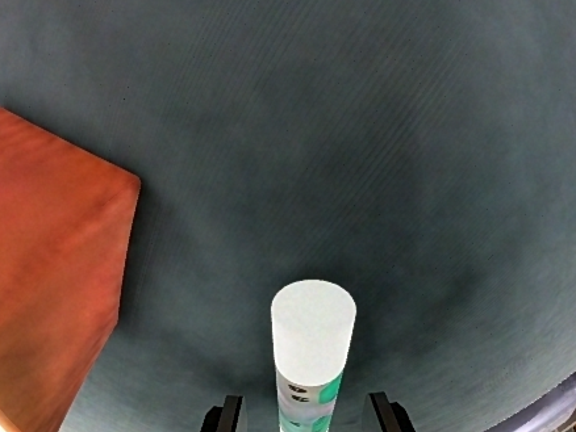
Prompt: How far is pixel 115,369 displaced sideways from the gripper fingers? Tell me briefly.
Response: Maybe 0.098 m to the left.

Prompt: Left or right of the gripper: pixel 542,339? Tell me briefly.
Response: right

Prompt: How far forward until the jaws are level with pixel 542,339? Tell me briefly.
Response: Pixel 542,339: 0.017 m.

